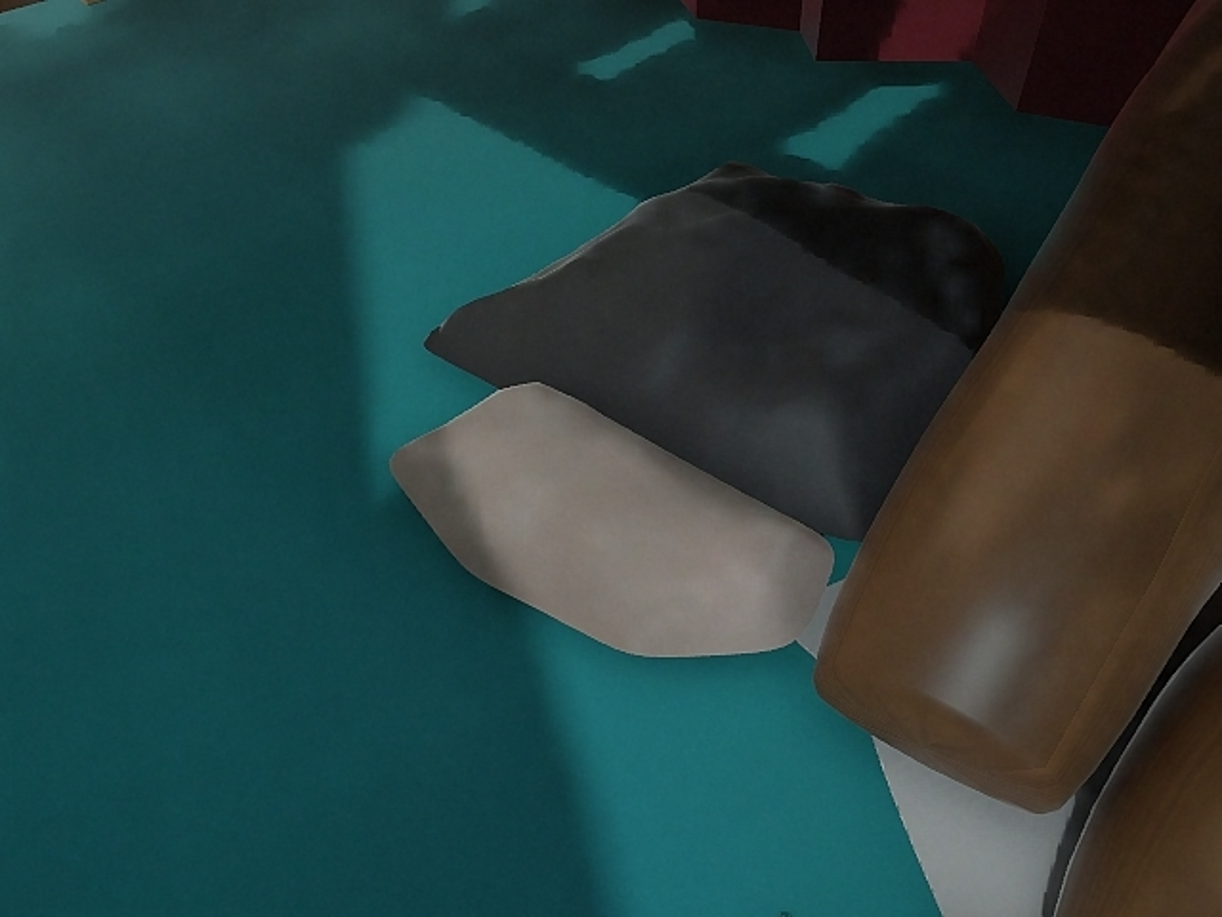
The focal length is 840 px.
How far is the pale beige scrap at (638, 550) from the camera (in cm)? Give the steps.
Actual span ~ 9.1 cm
Endpoints: (428, 433), (797, 638)
Apparent span = sqrt((797 - 428)**2 + (638 - 433)**2) = 422 px
Distance from the camera = focal length * actual span / apparent span = 840 * 9.1 / 422 = 18.1 cm
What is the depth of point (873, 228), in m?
0.221
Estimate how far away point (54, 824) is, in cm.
14.9
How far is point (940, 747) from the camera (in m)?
0.133
